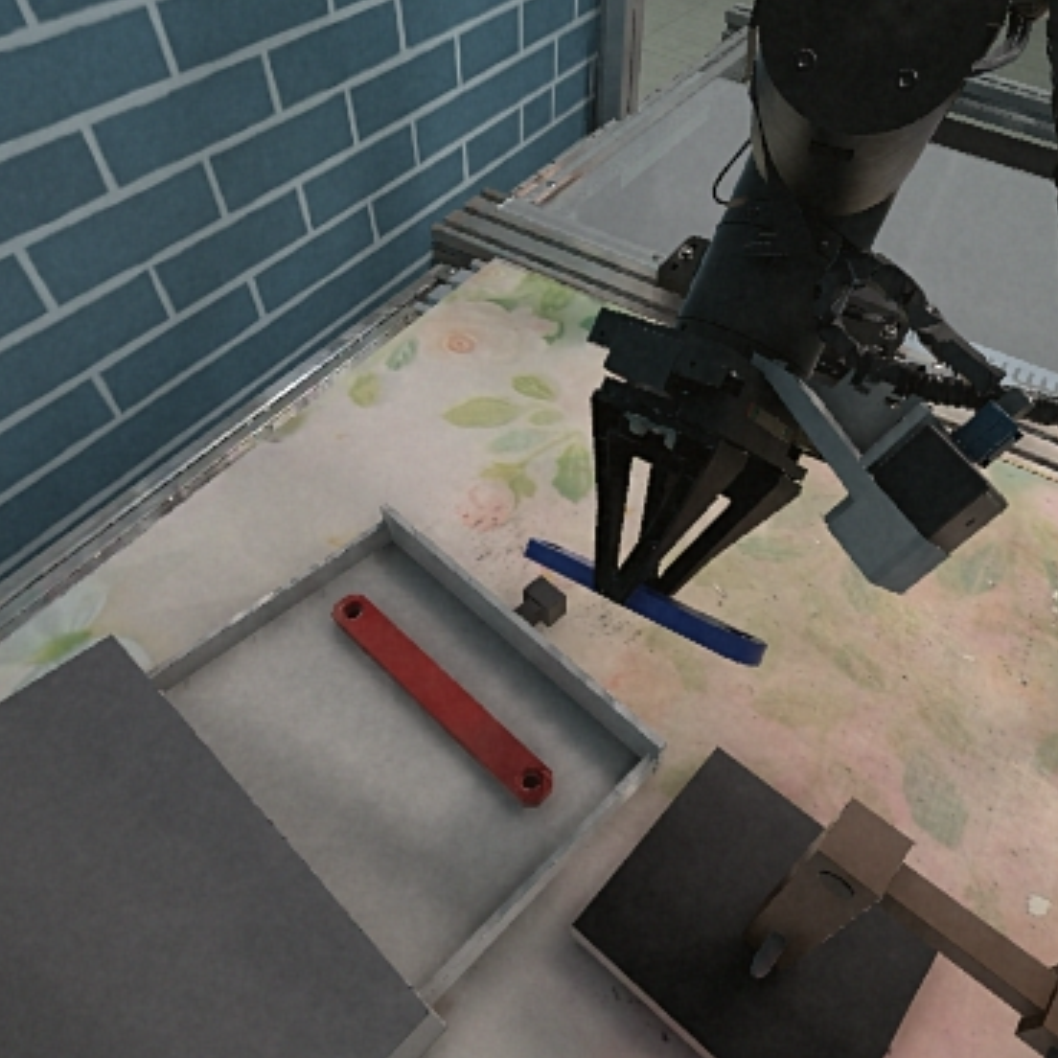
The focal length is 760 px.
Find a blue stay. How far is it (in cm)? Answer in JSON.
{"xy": [659, 608], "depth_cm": 29.3}
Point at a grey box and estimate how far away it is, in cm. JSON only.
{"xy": [145, 999], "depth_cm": 27.2}
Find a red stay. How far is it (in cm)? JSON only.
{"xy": [435, 702], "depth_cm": 38.2}
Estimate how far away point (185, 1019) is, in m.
0.27
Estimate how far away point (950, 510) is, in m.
0.23
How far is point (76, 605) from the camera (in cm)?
42.3
